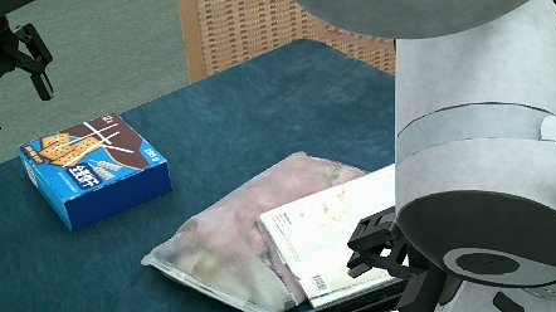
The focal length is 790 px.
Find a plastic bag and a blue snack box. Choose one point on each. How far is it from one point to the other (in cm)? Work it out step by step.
Plastic bag: at (198, 254), depth ≈ 91.3 cm
Blue snack box: at (131, 169), depth ≈ 101.8 cm
Offset across the image ≈ 14.3 cm
Depth offset = 101.8 − 91.3 = 10.5 cm
Total distance = √(offset across the image² + depth offset²) = √(14.3² + 10.5²) = 17.7 cm
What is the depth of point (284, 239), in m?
0.915
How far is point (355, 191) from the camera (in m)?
0.980
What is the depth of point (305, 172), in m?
1.032
